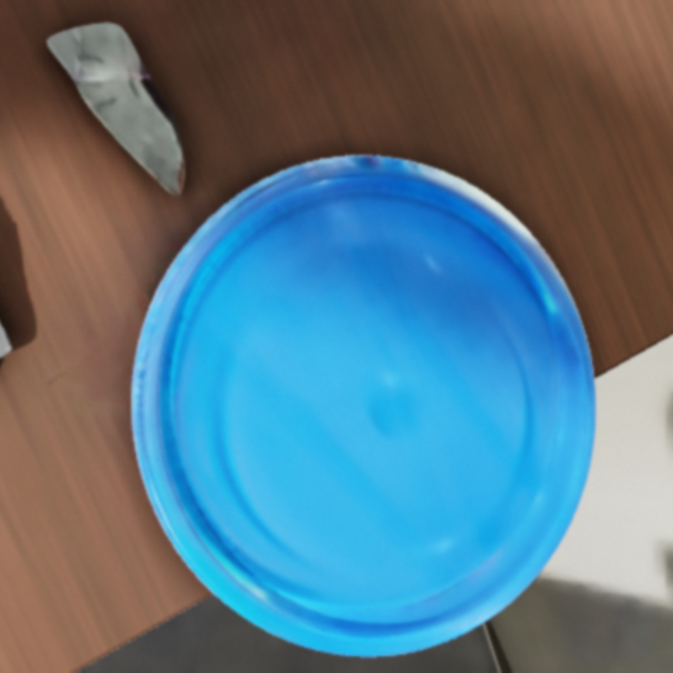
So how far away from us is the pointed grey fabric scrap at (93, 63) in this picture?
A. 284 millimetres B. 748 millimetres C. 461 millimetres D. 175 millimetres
A. 284 millimetres
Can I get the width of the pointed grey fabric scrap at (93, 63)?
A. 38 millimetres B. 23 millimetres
B. 23 millimetres
